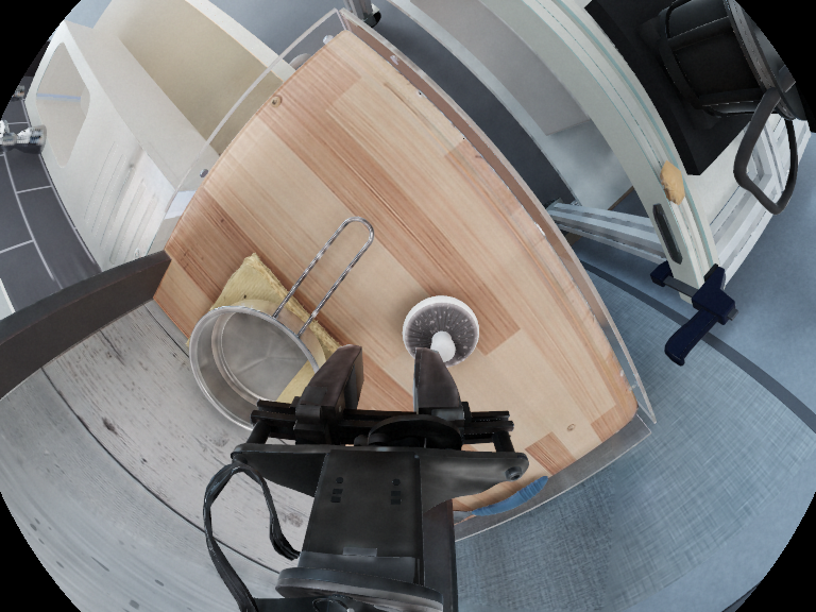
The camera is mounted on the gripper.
Question: lateral offset of the toy mushroom at column 459, row 340 from the gripper fingers? Measure in millimetres. Reply in plain English.
Answer: Laterally, the toy mushroom at column 459, row 340 lies away from the gripper tips by 40 millimeters to the right.

Question: I need to line up with the silver metal pot at column 258, row 366. How far sideways? Measure in millimetres. Reply in plain English.
Answer: The side offset from the fingertips to the silver metal pot at column 258, row 366 works out to 98 millimeters to the left.

Question: Forward gap along the approach axis between gripper tips and the toy mushroom at column 459, row 340? Measure in millimetres. Reply in plain English.
Answer: The toy mushroom at column 459, row 340 lies ahead of the gripper tips, along the gripper axis, by 30 millimeters.

